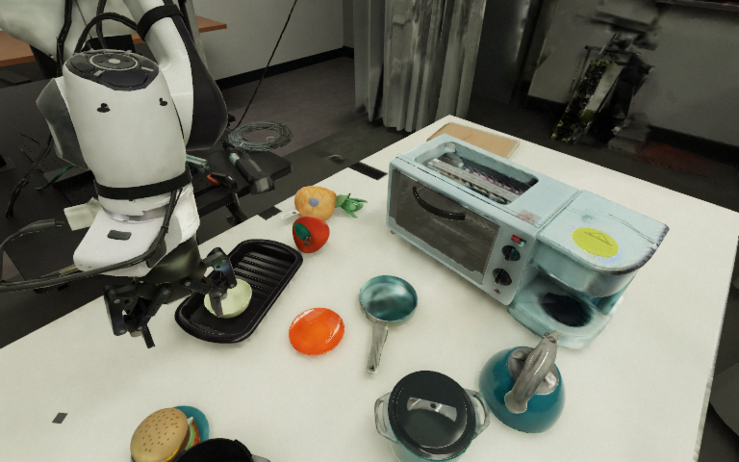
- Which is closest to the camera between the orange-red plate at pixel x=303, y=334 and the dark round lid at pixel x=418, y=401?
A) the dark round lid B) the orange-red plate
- A) the dark round lid
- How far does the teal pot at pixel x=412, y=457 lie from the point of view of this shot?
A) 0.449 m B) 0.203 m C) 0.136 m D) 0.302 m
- A) 0.449 m
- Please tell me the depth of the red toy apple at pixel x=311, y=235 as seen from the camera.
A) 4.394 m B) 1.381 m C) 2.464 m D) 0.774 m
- D) 0.774 m
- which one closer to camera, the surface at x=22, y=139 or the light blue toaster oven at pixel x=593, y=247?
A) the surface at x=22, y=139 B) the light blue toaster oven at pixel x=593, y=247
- B) the light blue toaster oven at pixel x=593, y=247
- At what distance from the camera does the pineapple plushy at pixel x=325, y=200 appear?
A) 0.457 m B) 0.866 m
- B) 0.866 m
